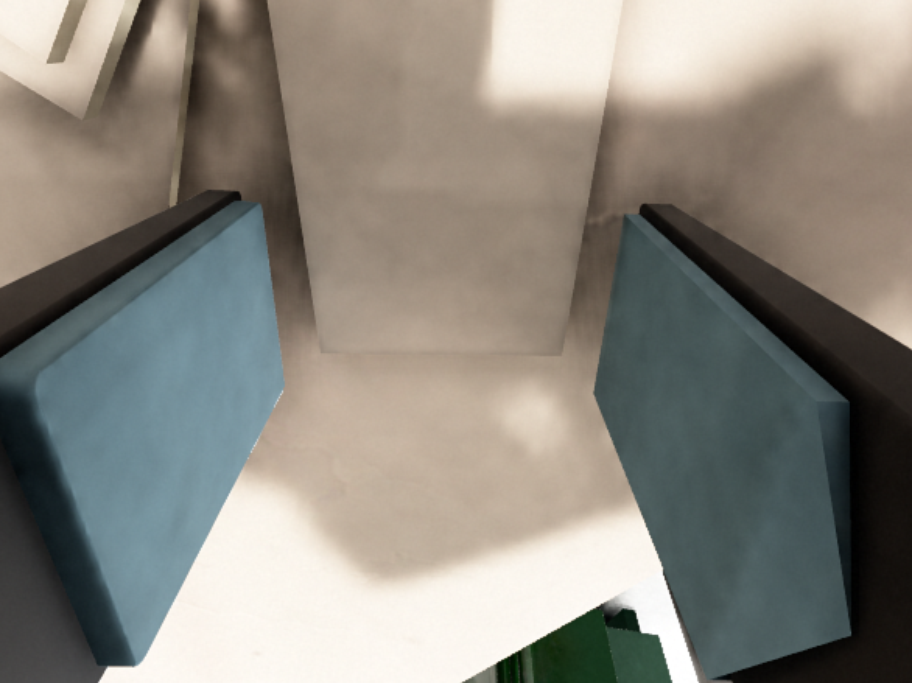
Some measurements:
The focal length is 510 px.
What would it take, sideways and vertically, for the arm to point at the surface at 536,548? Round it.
2 centimetres to the right, 7 centimetres down
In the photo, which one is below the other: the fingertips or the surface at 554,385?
The surface at 554,385
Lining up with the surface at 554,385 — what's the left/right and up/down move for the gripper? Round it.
2 centimetres to the right, 2 centimetres down
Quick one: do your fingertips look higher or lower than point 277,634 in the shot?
Higher
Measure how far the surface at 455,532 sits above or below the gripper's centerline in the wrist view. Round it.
6 centimetres down
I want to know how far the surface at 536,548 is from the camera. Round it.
Around 11 centimetres
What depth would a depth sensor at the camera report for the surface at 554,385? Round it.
Around 9 centimetres
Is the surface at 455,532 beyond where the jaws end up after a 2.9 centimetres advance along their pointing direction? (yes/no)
No
